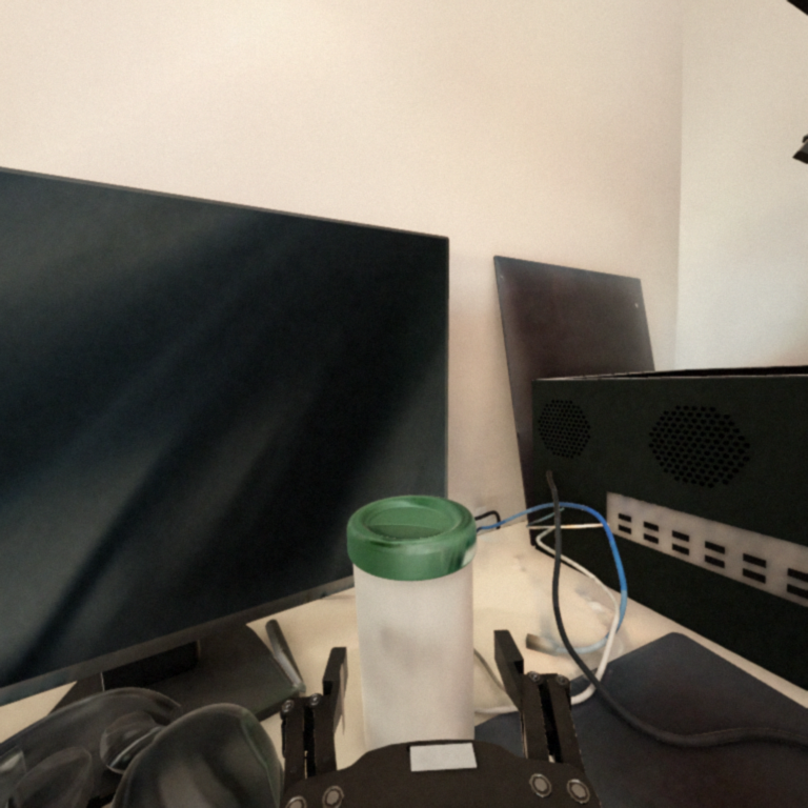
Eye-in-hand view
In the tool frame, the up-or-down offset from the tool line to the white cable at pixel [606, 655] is 3.0 inches down.
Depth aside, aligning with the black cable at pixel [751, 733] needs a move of 8.0 inches to the right and 3.3 inches down.
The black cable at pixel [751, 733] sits 8.4 inches from the camera.
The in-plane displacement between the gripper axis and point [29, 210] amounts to 8.5 inches to the left and 8.9 inches up.
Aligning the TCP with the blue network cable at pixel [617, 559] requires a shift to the right.
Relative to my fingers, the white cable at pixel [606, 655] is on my right.
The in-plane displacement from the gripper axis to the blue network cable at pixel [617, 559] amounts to 7.4 inches to the right and 1.1 inches down.
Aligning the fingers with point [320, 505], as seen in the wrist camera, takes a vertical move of 1.2 inches up.
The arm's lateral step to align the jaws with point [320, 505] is 2.9 inches to the left.
